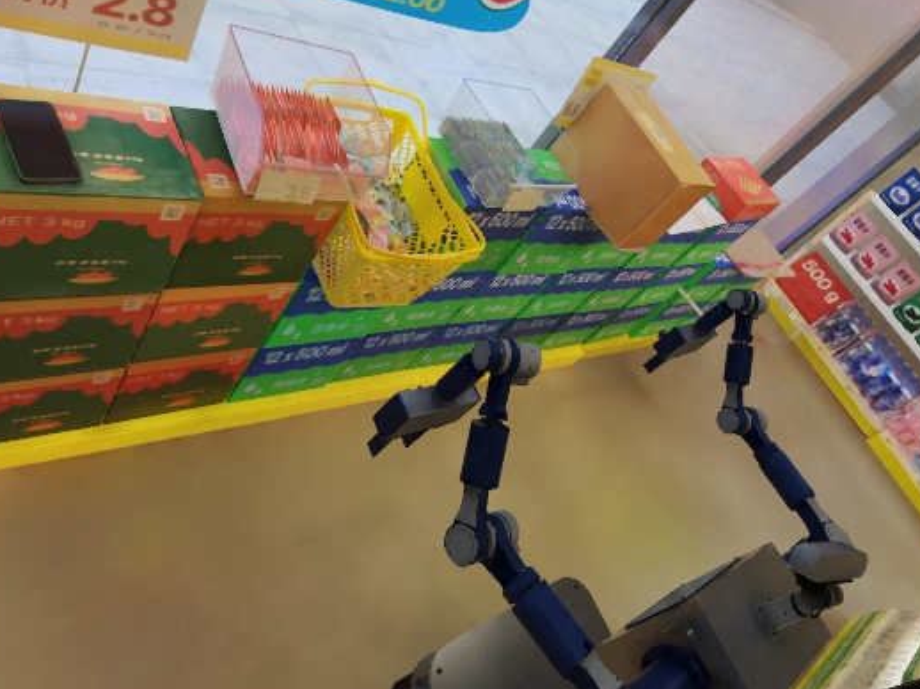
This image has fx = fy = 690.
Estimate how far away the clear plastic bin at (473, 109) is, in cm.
165.5
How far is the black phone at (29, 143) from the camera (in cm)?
100.0
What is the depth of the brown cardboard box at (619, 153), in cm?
186.0
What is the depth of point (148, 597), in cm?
153.7
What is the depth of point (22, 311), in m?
1.177
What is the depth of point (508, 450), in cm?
239.9
